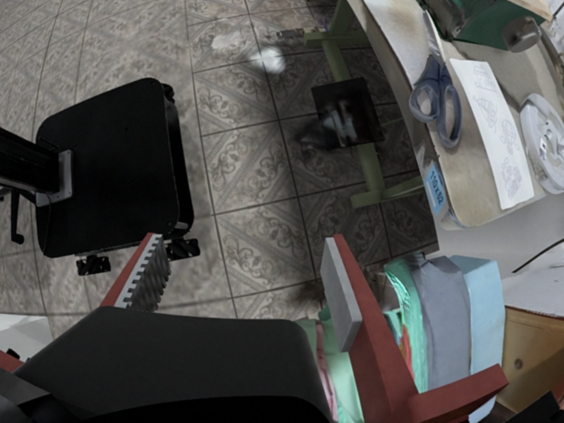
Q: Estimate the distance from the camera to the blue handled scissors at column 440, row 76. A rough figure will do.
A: 27 cm
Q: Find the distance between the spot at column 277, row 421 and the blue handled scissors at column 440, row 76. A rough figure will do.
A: 37 cm
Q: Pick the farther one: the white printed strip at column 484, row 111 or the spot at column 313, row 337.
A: the spot at column 313, row 337
